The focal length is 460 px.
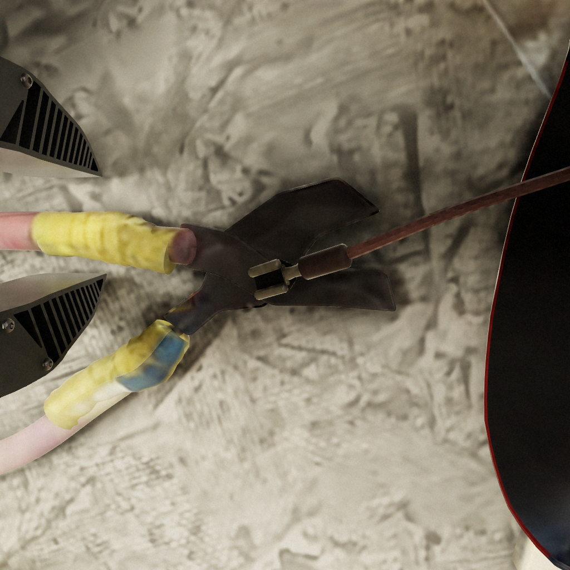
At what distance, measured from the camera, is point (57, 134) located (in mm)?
142

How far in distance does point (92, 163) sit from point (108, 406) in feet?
0.30

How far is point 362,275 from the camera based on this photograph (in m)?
0.16

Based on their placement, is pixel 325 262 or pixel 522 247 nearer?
pixel 325 262

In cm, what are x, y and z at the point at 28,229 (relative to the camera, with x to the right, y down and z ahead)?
(-9.2, -2.0, 16.6)

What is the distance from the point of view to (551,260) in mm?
152

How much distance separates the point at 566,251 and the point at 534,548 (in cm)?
10.8

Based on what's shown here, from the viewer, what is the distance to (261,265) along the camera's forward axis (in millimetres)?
106

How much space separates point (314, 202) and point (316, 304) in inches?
1.41

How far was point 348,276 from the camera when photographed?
16.2 cm

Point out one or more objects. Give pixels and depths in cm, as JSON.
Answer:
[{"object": "wire", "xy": [336, 258], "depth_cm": 9.3}, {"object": "pliers", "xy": [228, 255], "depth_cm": 16.5}]

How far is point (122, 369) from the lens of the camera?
16.8 cm

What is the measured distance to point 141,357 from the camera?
0.543ft

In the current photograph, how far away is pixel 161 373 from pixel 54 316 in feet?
0.14

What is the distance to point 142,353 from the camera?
0.17m

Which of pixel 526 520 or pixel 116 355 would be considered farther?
pixel 116 355

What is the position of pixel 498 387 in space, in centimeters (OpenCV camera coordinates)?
(6.9, 3.3, 15.0)

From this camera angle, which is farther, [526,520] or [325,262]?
[526,520]
